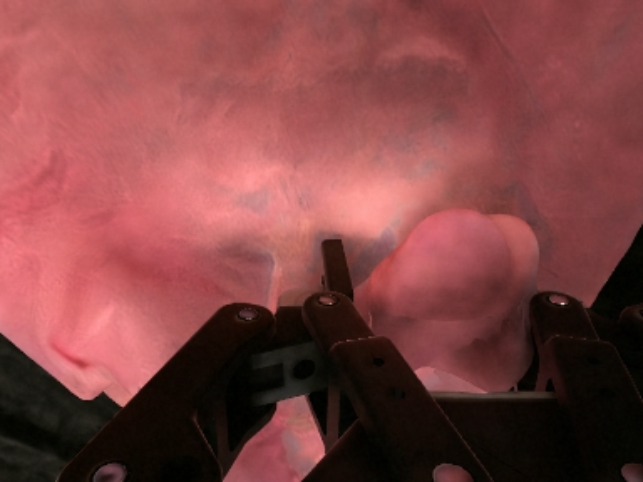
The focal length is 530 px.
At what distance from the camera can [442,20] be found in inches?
5.72

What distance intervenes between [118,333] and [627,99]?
0.169 m

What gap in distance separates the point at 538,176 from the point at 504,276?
0.232 feet

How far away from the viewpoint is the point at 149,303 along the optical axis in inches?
6.21

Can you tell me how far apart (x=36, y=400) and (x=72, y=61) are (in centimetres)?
15.9

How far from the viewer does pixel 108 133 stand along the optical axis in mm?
158

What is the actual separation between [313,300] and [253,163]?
54 millimetres

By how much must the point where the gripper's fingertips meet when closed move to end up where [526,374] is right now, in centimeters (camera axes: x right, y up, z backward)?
(2.3, -2.4, 4.1)

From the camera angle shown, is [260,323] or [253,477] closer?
[260,323]

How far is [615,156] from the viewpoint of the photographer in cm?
17.2

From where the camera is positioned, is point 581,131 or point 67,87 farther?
point 581,131

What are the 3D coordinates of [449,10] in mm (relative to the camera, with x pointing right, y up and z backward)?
(35, 63, -147)

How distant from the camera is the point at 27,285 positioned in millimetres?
162

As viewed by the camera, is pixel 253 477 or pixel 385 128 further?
pixel 253 477

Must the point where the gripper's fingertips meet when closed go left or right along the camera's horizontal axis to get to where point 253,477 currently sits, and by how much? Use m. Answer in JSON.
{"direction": "left", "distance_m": 0.049}

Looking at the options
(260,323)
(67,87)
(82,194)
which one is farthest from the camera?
(82,194)

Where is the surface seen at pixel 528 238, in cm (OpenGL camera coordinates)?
(5.0, 0.1, -13.2)

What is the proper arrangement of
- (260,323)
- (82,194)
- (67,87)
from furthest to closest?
(82,194) → (67,87) → (260,323)

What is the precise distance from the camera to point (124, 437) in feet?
0.271

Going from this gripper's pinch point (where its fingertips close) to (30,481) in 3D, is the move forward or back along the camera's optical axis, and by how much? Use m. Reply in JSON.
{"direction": "forward", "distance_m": 0.076}

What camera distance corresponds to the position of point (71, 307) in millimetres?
159

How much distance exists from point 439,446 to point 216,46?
0.394 feet

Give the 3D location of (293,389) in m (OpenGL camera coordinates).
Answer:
(-0.006, -0.034, -0.123)

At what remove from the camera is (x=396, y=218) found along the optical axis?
0.157 meters

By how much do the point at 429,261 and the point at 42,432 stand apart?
214 millimetres

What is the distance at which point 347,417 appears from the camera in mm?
103

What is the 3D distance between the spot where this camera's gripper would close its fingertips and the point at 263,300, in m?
0.048
